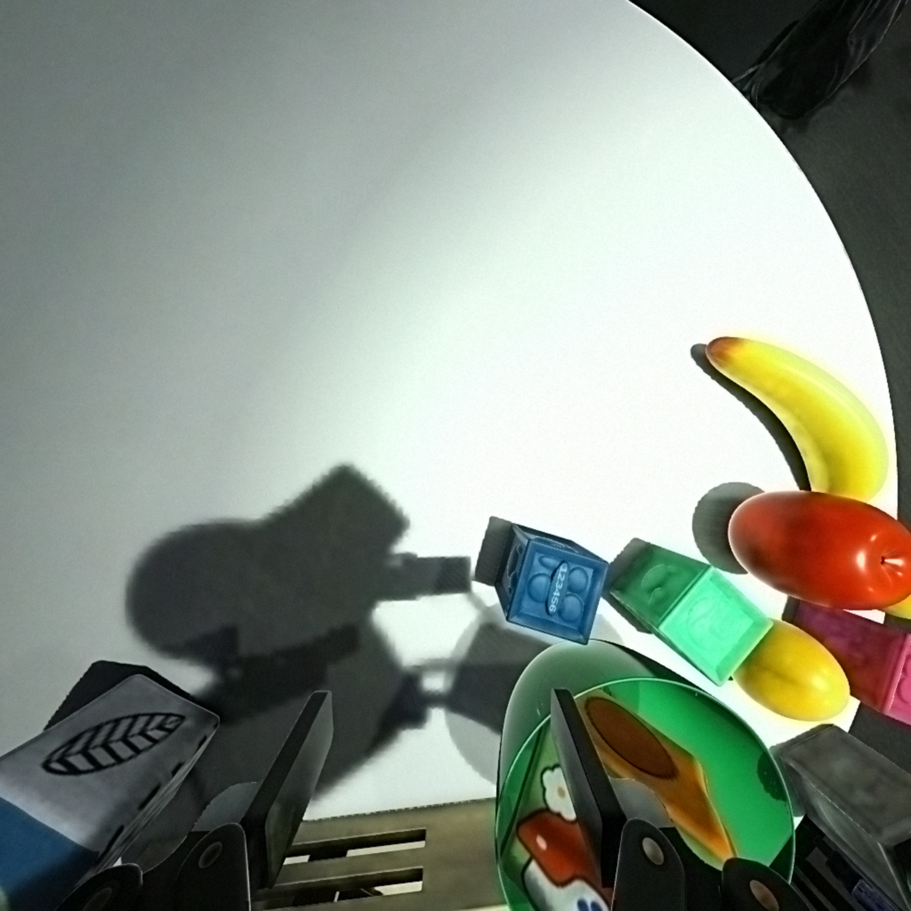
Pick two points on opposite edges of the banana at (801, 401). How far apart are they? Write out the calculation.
True size ≈ 14.4 cm
Edges: (753, 339), (875, 495)
Size in the image = √((875 − 753)² + (495 − 339)²) = 198 px
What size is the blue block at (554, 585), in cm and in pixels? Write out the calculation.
True size ≈ 7.4 cm
Edges: (498, 568), (599, 599)
Size in the image = √((599 − 498)² + (599 − 568)²) = 106 px
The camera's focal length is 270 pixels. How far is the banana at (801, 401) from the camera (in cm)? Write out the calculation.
Distance = focal length × true size / size in the image = 270 × 14.4 / 198 = 19.6 cm
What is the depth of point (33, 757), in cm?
14.9
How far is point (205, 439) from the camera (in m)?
0.224
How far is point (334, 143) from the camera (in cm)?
23.7
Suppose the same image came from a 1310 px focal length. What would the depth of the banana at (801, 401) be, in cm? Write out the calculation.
Distance = focal length × true size / size in the image = 1310 × 14.4 / 198 = 95.3 cm
